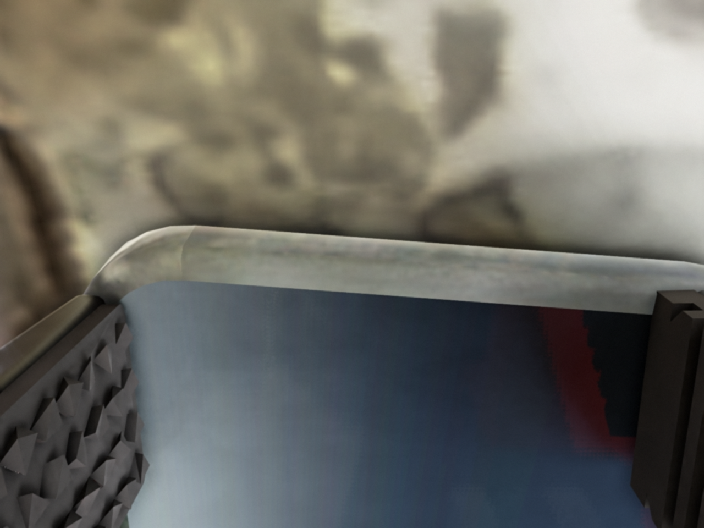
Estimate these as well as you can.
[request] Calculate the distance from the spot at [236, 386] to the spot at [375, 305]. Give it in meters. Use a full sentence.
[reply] The segment joining the spot at [236, 386] and the spot at [375, 305] has a length of 0.020 meters.
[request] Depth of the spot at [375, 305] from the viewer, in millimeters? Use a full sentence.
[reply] The z-distance from the camera to the spot at [375, 305] is 68 millimeters.
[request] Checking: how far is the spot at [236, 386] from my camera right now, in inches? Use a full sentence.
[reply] The camera sees the spot at [236, 386] at a depth of 2.9 inches.
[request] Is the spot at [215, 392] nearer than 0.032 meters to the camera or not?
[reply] no
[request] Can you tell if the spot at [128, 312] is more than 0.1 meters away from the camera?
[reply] no
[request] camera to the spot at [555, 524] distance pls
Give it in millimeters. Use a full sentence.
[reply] The camera sees the spot at [555, 524] at a depth of 82 millimeters.
